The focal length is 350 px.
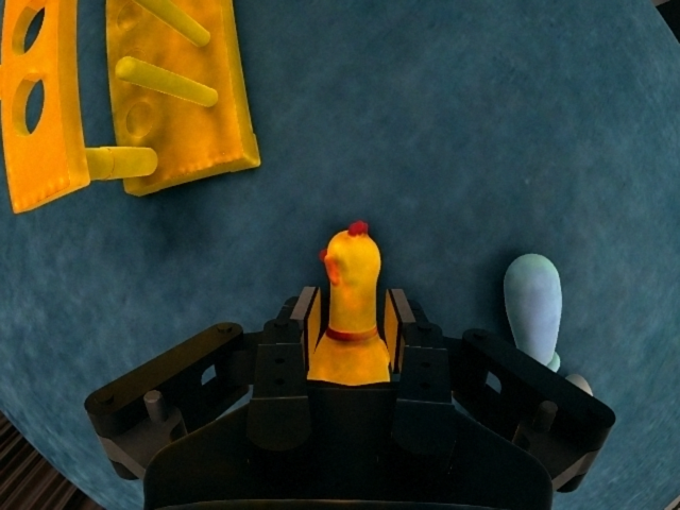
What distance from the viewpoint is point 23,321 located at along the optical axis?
0.664 ft

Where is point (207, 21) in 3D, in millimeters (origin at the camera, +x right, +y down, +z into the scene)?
(-64, -113, 133)

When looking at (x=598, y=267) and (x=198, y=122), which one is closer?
(x=198, y=122)

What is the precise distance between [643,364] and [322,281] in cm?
26.0

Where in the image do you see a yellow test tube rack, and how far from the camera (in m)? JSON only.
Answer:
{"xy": [166, 109], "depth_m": 0.145}

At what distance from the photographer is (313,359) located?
0.169 m

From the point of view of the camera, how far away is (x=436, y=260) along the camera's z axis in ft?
0.571

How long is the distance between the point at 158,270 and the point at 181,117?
0.088m

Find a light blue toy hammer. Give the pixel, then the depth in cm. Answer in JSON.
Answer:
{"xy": [529, 298], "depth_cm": 14.9}

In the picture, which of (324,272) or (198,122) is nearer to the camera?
(198,122)

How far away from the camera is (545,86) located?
147mm

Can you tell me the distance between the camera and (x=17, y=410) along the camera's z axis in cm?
23.7

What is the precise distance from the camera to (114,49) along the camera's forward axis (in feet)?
0.446

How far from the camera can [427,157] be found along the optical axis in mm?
161

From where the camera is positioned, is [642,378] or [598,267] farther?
[642,378]

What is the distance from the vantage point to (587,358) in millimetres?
188

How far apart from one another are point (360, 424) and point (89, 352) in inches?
9.24

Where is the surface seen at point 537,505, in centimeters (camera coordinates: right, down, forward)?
(3.5, 4.5, 4.3)

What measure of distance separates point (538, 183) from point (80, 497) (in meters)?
0.645
